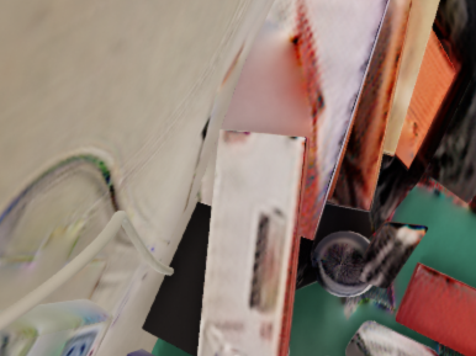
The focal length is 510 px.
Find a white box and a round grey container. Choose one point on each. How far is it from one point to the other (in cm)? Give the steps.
White box: pixel (233, 307), depth: about 41.8 cm
Round grey container: pixel (348, 269), depth: about 44.0 cm
Gap in the image plane: about 9.9 cm
Depth gap = 44.0 - 41.8 = 2.2 cm
Total distance = sqrt(gap in the image plane^2 + depth gap^2) = sqrt(9.9^2 + 2.2^2) = 10.1 cm
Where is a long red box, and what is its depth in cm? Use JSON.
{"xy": [440, 304], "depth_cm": 45.8}
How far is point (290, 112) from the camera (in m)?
0.441
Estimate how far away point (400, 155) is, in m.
0.496
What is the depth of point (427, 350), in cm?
47.2
